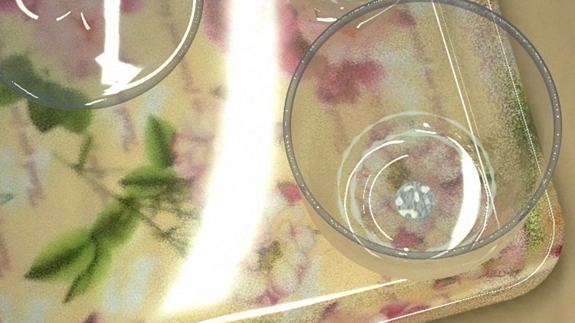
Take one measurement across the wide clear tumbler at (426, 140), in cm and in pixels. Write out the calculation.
Actual size ≈ 8.4 cm
Edges: (284, 140), (561, 140)
Size in pixels = 561 - 284 = 277 px
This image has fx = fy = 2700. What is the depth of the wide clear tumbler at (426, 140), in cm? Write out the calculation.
Distance = focal length · actual size / size in pixels = 2700 · 8.4 / 277 = 81.9 cm
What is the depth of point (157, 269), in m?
0.897
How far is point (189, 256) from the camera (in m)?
0.898
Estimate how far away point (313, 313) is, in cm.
89.3
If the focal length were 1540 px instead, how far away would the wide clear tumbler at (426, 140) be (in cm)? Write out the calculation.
Distance = focal length · actual size / size in pixels = 1540 · 8.4 / 277 = 46.7 cm
